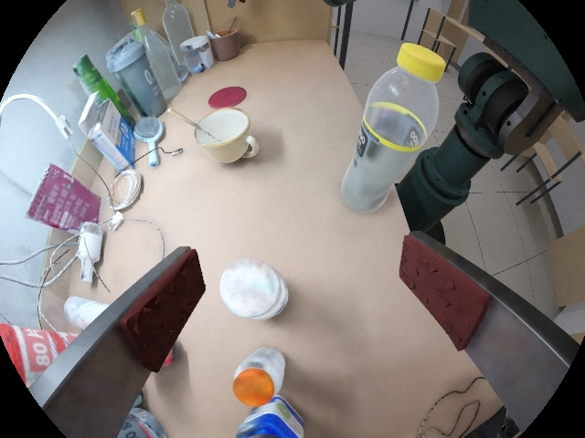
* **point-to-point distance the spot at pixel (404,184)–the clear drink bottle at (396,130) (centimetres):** 38.6
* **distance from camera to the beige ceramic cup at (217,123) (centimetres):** 33.7
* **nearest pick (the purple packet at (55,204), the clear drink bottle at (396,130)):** clear drink bottle
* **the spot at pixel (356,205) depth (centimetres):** 29.9
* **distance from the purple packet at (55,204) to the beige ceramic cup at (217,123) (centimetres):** 33.1
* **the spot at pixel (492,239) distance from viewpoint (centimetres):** 103.7
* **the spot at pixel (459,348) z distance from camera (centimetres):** 3.4
